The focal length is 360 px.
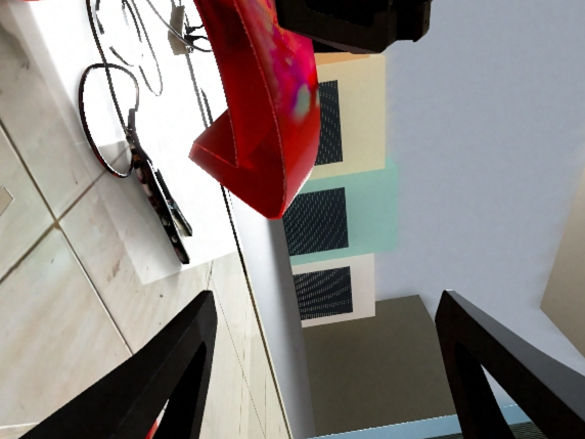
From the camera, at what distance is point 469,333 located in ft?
0.300

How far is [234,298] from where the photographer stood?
1155mm

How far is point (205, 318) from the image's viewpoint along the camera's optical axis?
0.331ft

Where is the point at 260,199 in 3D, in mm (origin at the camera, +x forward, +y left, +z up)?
(242, 22, 14)

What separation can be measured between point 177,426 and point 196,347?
20 millimetres

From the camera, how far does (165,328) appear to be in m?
0.086

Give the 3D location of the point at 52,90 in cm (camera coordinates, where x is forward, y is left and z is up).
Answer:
(38.6, 25.4, 13.7)

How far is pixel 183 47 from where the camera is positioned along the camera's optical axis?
868mm

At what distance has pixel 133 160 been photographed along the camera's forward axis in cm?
54.3

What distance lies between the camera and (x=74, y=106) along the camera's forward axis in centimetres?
42.1

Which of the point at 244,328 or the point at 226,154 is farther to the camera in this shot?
the point at 244,328

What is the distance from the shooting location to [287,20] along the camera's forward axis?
0.150 metres

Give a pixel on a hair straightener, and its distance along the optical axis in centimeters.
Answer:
[152,172], 55.2 centimeters

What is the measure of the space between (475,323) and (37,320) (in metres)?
0.353

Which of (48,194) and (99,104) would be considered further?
(99,104)

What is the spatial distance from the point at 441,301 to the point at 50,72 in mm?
449

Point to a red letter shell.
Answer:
(260,145)

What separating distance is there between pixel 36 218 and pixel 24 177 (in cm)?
3.8

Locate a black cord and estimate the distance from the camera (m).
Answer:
(95, 66), 0.471 m

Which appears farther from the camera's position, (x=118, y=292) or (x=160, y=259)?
(x=160, y=259)
